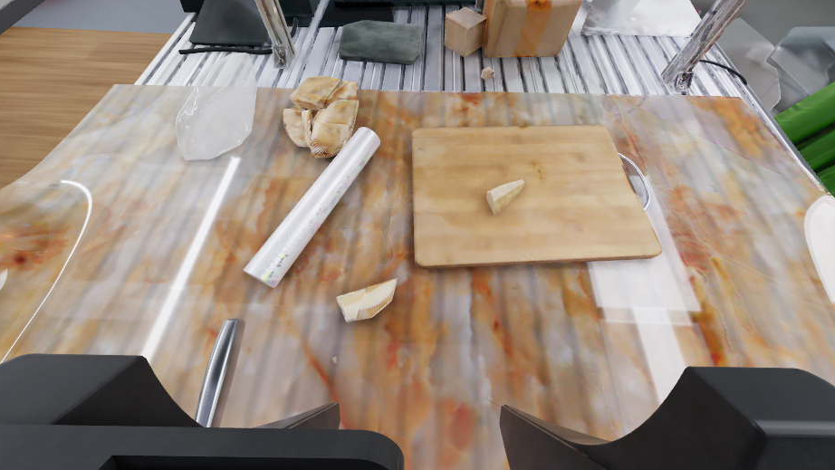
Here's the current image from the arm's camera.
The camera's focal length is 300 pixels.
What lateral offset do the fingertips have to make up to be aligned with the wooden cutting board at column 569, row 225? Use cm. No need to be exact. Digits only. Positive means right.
+20

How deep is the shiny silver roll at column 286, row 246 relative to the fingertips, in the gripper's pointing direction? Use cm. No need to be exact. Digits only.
24

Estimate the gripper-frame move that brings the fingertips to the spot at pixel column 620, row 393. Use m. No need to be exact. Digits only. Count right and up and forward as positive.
(+0.22, -0.16, +0.15)

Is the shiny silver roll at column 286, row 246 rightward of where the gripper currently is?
Nope

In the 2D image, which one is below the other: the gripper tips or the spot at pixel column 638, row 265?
The gripper tips

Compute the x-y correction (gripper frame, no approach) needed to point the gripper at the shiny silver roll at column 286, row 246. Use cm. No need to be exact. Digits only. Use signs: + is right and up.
(-17, -2)

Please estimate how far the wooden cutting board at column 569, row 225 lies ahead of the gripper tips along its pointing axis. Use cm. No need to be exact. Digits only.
29

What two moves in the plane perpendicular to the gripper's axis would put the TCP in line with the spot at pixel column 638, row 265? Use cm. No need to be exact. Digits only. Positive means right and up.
(+29, -6)

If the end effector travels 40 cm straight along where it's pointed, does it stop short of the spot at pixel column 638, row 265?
Nope

